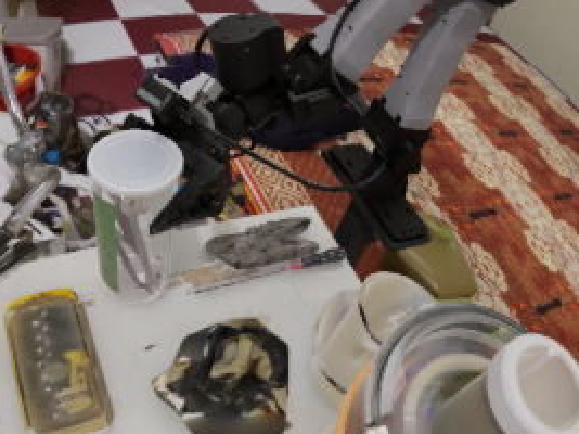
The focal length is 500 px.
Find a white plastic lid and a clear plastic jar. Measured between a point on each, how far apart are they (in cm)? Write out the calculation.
White plastic lid: at (146, 174), depth ≈ 43.2 cm
Clear plastic jar: at (146, 257), depth ≈ 49.9 cm
Gap in the image plane ≈ 7.1 cm
Depth gap = 49.9 - 43.2 = 6.7 cm
Straight-line distance = √(gap in the image plane² + depth gap²) = √(7.1² + 6.7²) = 9.8 cm
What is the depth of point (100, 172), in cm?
42.6
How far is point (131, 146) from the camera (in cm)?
45.2
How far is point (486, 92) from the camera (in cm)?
174.4
